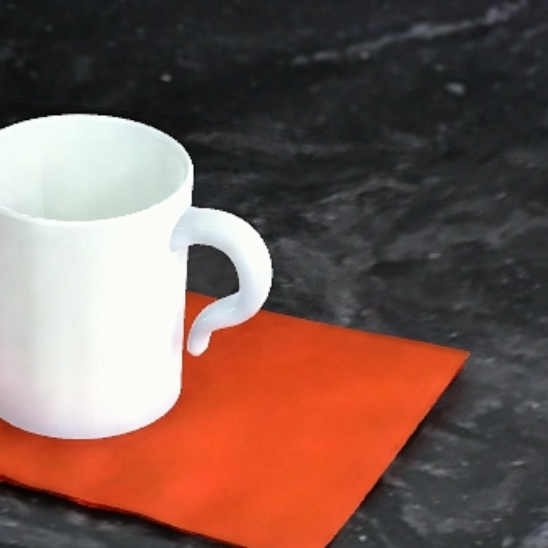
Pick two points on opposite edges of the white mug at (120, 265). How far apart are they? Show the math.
True span ≈ 10.2 cm
Edges: (107, 117), (136, 429)
Span in pixels = √((136 - 107)² + (429 - 117)²) = 313 px
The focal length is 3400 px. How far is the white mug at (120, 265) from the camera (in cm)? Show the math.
Distance = focal length × true span / span in pixels = 3400 × 10.2 / 313 = 110.8 cm
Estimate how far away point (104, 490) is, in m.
1.070
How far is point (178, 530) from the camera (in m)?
1.059
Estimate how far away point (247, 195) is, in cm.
124.0
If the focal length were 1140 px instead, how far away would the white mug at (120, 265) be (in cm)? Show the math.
Distance = focal length × true span / span in pixels = 1140 × 10.2 / 313 = 37.2 cm
